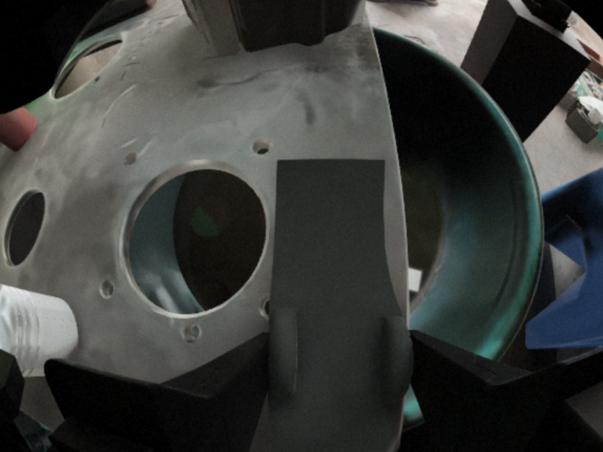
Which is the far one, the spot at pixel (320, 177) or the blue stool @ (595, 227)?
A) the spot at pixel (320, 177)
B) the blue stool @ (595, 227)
B)
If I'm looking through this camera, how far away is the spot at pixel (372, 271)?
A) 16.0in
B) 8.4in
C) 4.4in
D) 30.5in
C)
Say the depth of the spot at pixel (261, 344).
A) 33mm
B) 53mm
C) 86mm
C)
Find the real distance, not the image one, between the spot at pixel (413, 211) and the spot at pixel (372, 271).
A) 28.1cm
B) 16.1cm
A)
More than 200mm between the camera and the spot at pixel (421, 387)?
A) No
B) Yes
A)
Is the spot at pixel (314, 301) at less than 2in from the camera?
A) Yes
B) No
B)
